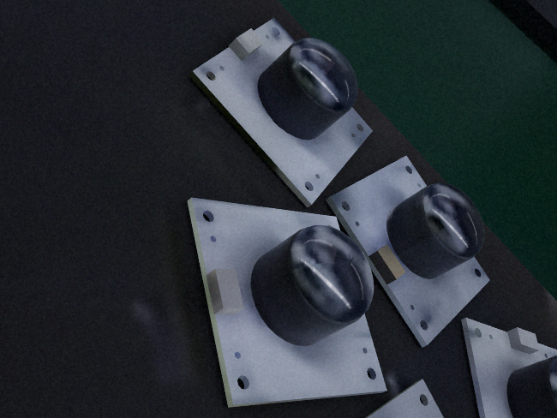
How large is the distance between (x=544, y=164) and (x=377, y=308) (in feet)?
0.895

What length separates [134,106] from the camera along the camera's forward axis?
0.149 metres

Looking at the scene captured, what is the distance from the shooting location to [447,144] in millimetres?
350

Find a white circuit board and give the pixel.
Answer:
(439,258)

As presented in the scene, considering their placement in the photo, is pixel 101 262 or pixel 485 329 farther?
pixel 485 329

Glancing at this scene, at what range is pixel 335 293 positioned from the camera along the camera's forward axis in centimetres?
13.2

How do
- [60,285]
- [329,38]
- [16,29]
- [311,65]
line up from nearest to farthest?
[60,285], [16,29], [311,65], [329,38]

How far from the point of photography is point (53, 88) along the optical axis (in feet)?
0.453

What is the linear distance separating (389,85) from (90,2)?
213 mm

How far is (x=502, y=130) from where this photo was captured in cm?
39.4

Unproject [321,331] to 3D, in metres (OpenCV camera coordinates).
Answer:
(0.008, 0.023, 0.137)

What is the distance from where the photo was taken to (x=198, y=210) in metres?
0.143

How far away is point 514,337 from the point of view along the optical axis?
0.190 meters

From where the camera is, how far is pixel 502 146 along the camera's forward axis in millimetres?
384

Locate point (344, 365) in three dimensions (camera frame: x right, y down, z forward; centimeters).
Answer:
(1.4, 3.3, 14.8)

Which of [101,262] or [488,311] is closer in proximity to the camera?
[101,262]

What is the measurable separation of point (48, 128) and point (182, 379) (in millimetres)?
53

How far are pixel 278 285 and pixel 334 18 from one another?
0.783 ft
